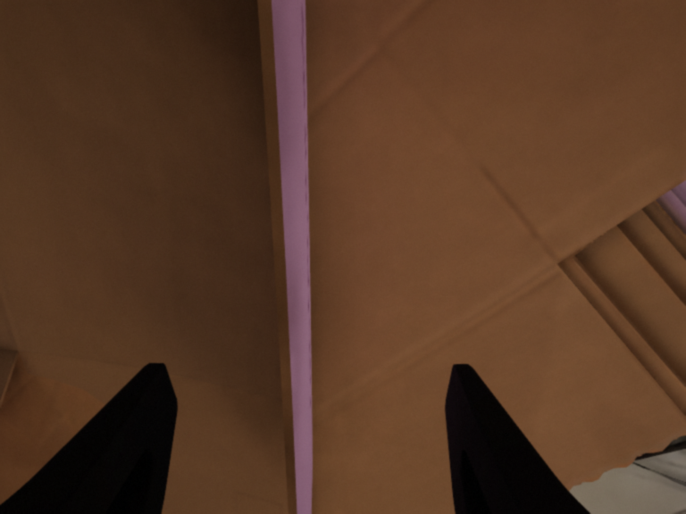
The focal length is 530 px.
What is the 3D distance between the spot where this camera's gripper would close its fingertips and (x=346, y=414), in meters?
0.15

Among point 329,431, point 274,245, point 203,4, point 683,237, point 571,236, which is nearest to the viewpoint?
point 274,245

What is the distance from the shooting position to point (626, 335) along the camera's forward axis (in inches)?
8.20

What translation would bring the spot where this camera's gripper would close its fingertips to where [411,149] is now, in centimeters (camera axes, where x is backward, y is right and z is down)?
(-8.3, 3.1, -6.3)

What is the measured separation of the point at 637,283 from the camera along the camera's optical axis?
0.686 ft

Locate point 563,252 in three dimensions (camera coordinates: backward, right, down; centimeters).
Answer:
(-19.5, 8.1, -0.2)

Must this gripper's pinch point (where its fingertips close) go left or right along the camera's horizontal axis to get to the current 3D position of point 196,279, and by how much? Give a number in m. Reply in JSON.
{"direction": "left", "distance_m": 0.053}

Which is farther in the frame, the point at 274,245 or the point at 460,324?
the point at 460,324

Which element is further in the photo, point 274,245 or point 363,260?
point 363,260

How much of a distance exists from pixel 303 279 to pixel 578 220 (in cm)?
11.9

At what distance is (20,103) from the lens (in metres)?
0.20

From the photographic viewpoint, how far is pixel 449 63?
0.17 metres

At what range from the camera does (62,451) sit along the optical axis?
7.5 centimetres

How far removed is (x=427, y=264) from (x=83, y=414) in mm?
192

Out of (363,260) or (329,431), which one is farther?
(329,431)

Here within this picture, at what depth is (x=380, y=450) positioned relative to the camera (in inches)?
9.83

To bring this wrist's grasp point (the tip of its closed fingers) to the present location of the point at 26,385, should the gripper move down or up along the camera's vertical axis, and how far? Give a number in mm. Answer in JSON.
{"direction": "down", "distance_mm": 40}

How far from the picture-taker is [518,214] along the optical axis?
0.628ft

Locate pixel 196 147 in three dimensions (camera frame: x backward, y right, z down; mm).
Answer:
(-189, -52, -39)

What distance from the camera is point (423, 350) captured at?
222 millimetres

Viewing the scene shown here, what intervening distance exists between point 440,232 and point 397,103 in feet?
0.17

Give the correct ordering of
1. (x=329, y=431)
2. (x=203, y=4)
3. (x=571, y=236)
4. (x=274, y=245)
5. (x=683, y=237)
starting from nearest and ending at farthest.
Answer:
(x=274, y=245)
(x=203, y=4)
(x=571, y=236)
(x=683, y=237)
(x=329, y=431)

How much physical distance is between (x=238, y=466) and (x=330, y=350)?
82 millimetres

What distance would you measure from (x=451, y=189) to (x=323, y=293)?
6.7 centimetres

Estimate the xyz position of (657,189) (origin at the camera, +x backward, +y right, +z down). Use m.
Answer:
(-0.181, 0.107, -0.023)

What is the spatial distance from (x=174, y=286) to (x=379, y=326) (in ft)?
0.28

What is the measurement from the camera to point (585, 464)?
23.6 cm
